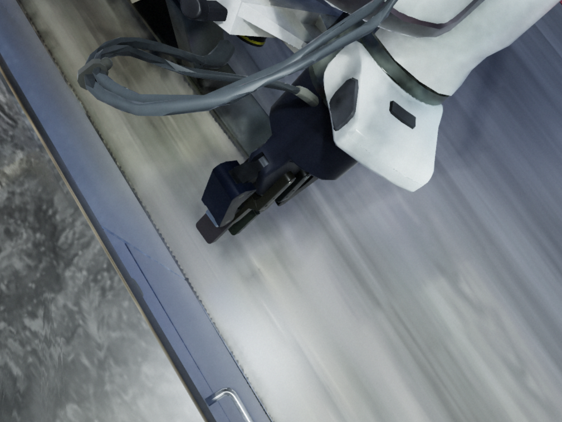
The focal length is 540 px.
<question>In terms of depth, which comes first from the camera: the spot at (394, 301) or the spot at (83, 389)?</question>
<answer>the spot at (83, 389)</answer>
<question>Does the spot at (331, 250) lie beyond 0.6 meters of the camera?</question>
<answer>yes</answer>
<question>Estimate the distance that separates the spot at (513, 229) and the spot at (83, 389).</question>
<answer>about 1.17 meters</answer>
<question>Distance of the spot at (176, 188) from the lens?</question>
<answer>about 1.28 meters</answer>
<question>Find the depth of the spot at (397, 421).</question>
<answer>about 1.19 meters</answer>
